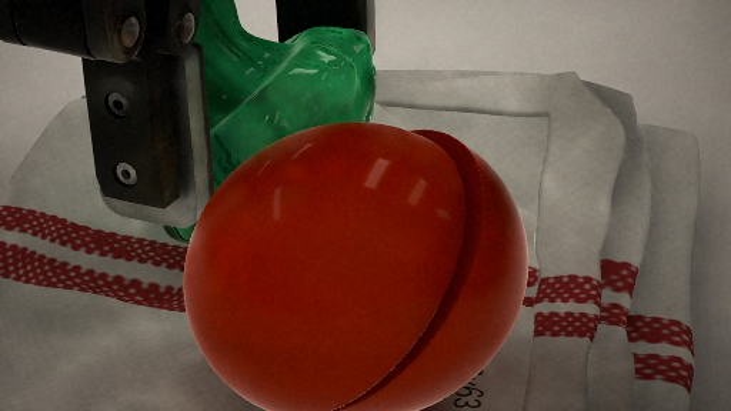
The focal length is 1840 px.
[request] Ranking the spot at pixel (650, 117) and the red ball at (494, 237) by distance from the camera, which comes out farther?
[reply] The spot at pixel (650, 117).
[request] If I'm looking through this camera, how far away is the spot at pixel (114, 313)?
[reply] About 14.4 inches.
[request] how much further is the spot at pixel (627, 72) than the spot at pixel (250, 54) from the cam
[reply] About 4.6 inches.
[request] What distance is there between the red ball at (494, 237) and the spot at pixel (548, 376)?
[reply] About 1.5 inches.
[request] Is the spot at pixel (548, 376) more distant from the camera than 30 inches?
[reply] Nope.
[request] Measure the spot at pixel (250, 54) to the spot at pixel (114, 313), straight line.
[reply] About 2.3 inches.
